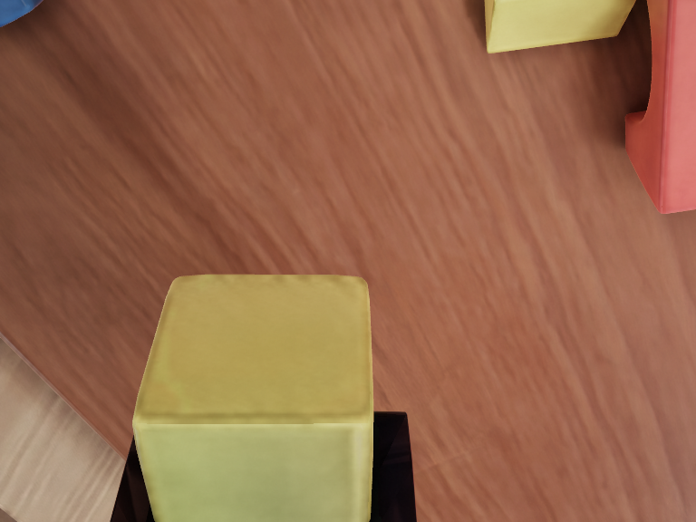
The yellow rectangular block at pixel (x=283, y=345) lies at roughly 10.2 cm from the camera.
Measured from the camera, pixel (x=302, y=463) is 9.6 cm away.
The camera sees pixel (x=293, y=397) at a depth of 9.5 cm.
